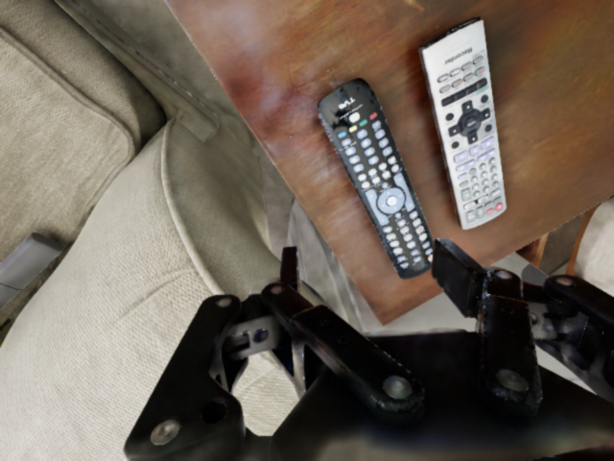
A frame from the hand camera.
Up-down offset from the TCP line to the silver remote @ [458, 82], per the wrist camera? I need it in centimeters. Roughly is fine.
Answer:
Viewed through the wrist-mounted camera, the silver remote @ [458, 82] is displaced vertically from the gripper's boresight by 9 centimeters up.
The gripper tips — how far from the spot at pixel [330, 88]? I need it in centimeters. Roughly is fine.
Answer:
Measured from the fingertips, the spot at pixel [330, 88] is 17 centimeters away.
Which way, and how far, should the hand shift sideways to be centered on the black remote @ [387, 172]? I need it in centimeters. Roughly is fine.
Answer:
The lateral move that lines the hand up with the black remote @ [387, 172] is 5 centimeters right.
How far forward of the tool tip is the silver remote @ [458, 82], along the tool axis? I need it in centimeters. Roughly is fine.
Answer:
Ignoring sideways offset, the silver remote @ [458, 82] is ahead of the fingertips along the gripper's axis by 13 centimeters.
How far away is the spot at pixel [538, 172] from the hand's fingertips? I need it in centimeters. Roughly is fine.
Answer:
The spot at pixel [538, 172] is located 29 centimeters from the end effector's fingertips.
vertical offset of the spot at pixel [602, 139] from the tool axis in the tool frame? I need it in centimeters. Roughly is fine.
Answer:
To line the gripper up with the spot at pixel [602, 139] in its own frame, it must move 4 centimeters up.
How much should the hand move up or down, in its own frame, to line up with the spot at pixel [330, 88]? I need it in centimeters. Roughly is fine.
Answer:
The TCP, moving up or down in the gripper frame to center on the spot at pixel [330, 88], needs to go 8 centimeters up.
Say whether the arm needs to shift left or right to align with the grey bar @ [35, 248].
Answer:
The side of the gripper that the grey bar @ [35, 248] is on is the left.
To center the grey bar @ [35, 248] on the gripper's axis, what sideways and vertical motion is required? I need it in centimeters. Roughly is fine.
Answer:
The alignment correction needed for the grey bar @ [35, 248] in the end effector's frame is 37 centimeters left and 10 centimeters down.
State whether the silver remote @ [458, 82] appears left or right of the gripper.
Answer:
To grasp the silver remote @ [458, 82], the jaws have to slide right.
